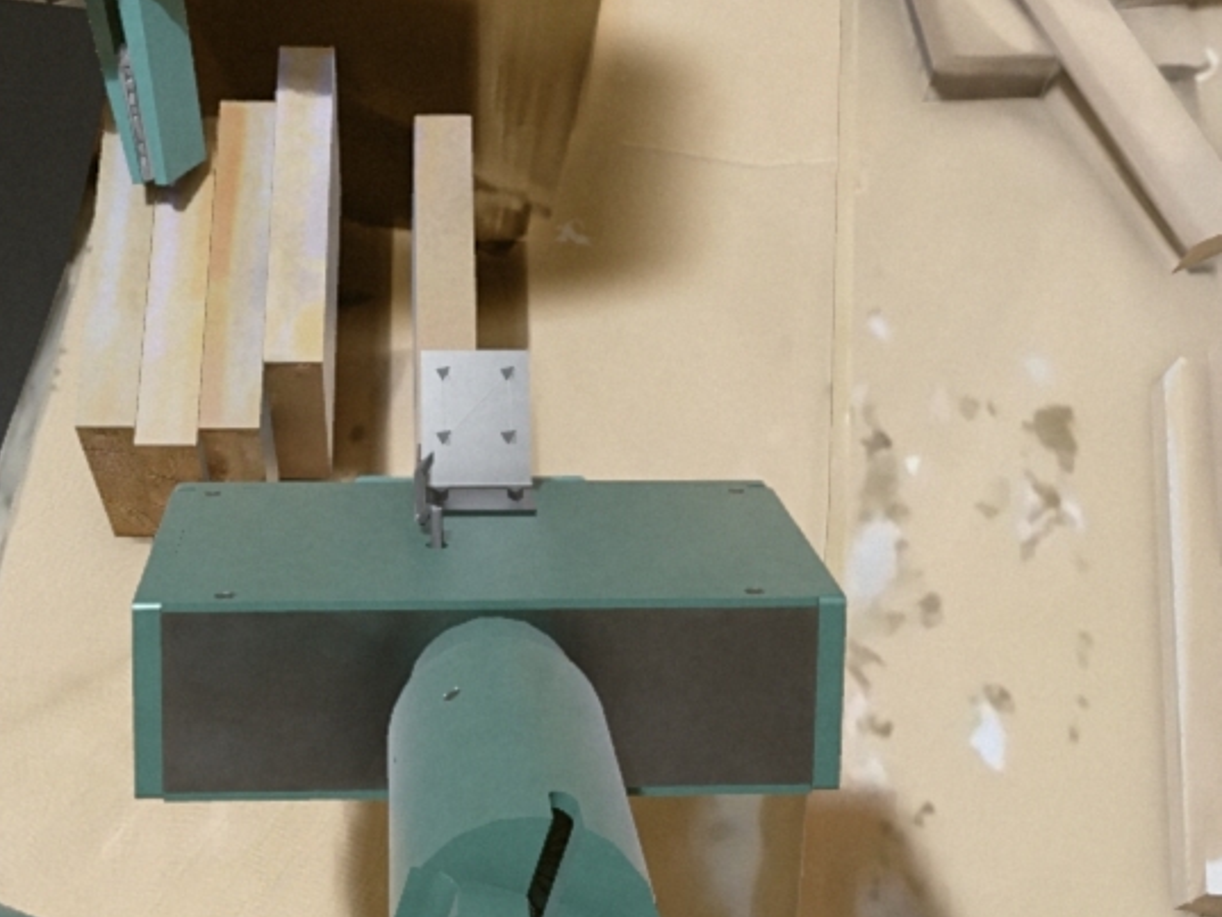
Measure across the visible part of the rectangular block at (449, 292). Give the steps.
Real span: about 2.1 cm
Edge pixels: (411, 292), (475, 292)
Apparent span = 475 - 411 = 64 px
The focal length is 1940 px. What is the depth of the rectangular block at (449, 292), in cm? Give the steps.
Distance from the camera = focal length * real span / apparent span = 1940 * 2.1 / 64 = 63.7 cm
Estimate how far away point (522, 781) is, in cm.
32.0
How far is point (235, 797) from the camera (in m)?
0.408
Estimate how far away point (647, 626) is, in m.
0.407
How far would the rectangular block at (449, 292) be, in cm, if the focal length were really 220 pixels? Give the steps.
Distance from the camera = focal length * real span / apparent span = 220 * 2.1 / 64 = 7.2 cm
